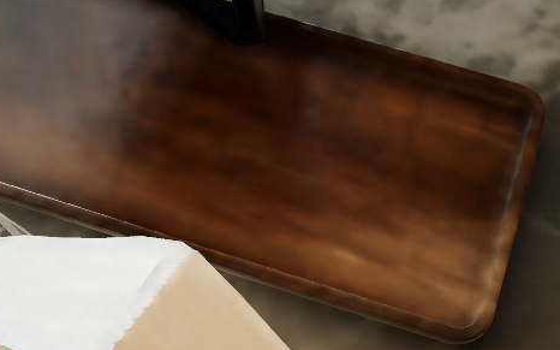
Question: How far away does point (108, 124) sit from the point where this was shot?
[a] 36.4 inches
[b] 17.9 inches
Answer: b

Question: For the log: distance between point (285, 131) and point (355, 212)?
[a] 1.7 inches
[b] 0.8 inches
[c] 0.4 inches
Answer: a

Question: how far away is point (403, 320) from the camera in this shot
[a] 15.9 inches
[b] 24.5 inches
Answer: a

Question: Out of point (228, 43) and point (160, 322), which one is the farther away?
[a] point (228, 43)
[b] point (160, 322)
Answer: a

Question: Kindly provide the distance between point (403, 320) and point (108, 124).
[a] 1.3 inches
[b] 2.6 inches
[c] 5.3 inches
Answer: c

